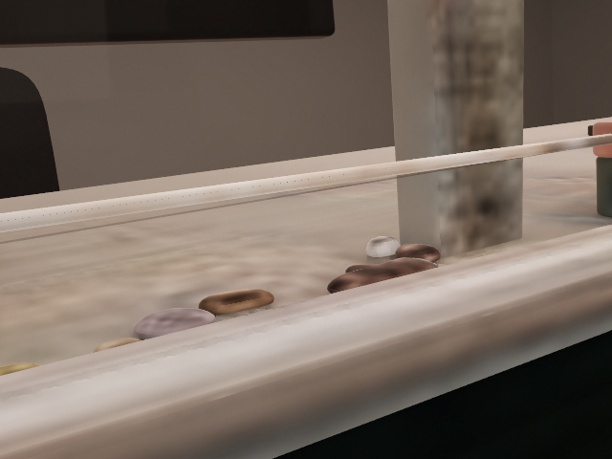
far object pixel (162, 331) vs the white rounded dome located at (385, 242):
white rounded dome located at (385, 242)
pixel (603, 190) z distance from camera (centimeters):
42.6
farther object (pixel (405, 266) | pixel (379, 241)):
pixel (379, 241)
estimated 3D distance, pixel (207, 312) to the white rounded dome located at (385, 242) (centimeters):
13.9
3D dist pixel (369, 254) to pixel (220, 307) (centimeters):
12.3
